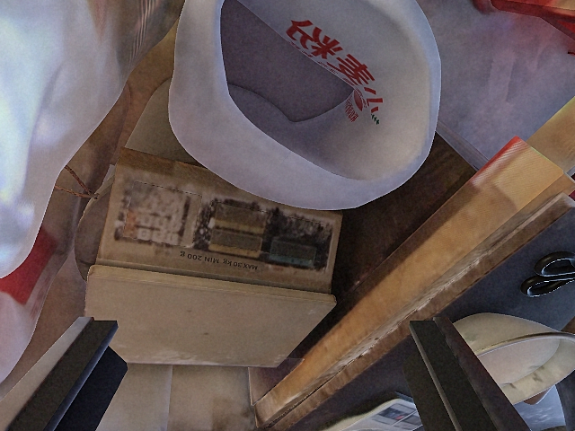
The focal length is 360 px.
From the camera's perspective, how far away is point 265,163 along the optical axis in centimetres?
36.9

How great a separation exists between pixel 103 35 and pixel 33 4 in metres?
0.07

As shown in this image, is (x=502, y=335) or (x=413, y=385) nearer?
(x=413, y=385)

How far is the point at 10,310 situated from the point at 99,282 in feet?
0.43

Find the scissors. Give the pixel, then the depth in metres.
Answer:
(549, 273), 0.408 metres

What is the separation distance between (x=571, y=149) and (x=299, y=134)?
375 millimetres

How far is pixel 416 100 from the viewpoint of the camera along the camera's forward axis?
39.3 cm

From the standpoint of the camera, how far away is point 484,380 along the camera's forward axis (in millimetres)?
88

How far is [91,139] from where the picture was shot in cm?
57.3

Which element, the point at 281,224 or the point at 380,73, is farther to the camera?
the point at 281,224

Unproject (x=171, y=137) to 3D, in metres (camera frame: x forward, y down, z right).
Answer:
(0.527, -0.114, -0.171)

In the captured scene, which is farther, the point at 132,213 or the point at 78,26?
the point at 132,213

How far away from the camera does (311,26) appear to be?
362 millimetres

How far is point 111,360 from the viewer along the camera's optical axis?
0.11 metres

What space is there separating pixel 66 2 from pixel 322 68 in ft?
1.72

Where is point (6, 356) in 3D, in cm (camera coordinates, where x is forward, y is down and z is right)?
(46.0, 18.2, -36.1)

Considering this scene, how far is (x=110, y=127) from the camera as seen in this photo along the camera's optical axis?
0.64 m

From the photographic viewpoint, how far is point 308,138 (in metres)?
0.58
